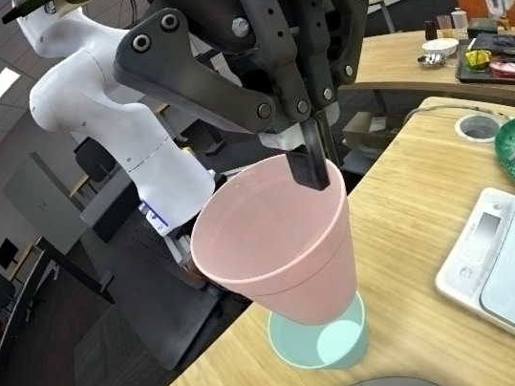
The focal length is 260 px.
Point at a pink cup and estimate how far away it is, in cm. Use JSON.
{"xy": [312, 268], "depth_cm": 9.1}
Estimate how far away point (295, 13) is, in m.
0.082
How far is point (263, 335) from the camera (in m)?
0.272
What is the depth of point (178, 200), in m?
0.449
